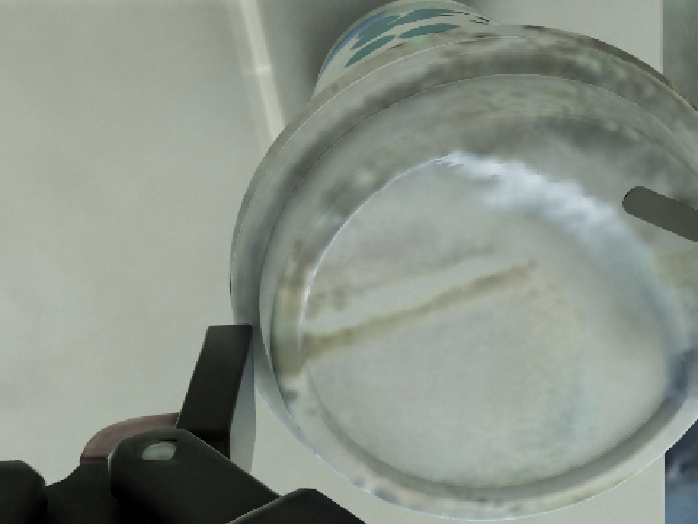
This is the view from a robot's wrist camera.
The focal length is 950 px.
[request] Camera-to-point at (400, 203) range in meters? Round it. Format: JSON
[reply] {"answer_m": 0.15}
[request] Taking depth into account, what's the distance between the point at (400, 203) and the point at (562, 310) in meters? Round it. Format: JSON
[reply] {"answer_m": 0.03}
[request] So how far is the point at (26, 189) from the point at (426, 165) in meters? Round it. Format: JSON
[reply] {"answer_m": 0.17}
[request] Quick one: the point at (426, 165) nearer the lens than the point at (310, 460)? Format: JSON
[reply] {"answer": true}
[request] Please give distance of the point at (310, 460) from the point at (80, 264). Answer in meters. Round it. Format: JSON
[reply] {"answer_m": 0.11}
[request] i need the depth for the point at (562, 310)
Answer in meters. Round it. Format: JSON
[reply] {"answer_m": 0.16}
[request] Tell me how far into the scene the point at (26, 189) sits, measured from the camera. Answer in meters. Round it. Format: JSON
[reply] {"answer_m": 0.28}
